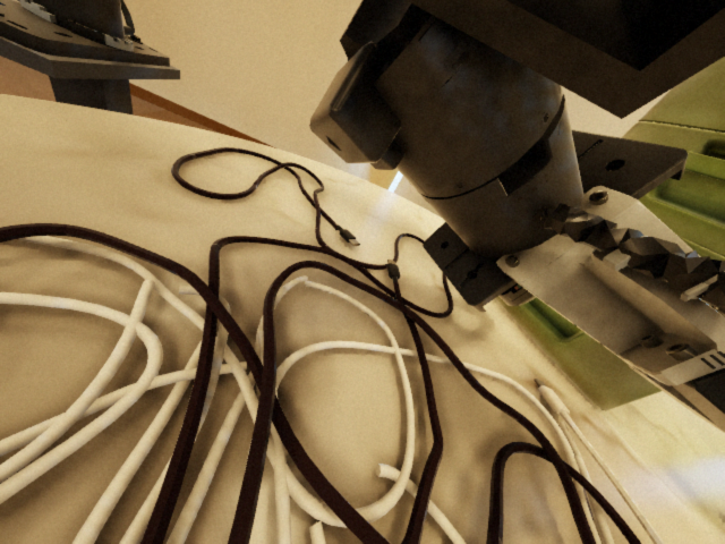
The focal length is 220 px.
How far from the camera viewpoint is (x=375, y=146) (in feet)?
0.204

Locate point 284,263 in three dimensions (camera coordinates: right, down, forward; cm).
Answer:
(-5.1, -0.6, 14.1)

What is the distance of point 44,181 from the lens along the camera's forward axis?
0.108m

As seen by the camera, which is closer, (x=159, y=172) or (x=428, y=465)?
(x=428, y=465)

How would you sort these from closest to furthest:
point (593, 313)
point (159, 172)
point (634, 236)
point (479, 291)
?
1. point (634, 236)
2. point (593, 313)
3. point (479, 291)
4. point (159, 172)

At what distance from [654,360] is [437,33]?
116 mm

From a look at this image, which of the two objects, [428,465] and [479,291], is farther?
[479,291]

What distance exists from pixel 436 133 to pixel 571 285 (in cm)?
8.7

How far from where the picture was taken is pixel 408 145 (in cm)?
7.0

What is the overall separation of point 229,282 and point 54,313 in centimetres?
5.3

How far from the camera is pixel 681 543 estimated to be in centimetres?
11.8

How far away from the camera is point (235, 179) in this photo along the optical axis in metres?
0.192

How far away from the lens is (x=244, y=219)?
0.513ft

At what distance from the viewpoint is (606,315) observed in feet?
0.287

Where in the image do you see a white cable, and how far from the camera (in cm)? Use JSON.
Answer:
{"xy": [641, 517], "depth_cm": 9.6}

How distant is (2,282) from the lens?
0.240ft

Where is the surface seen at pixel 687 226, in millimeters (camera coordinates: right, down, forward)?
(224, -32, 150)

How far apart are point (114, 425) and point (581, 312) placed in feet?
0.548

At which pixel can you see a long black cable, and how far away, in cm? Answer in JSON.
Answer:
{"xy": [216, 248], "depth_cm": 10.8}
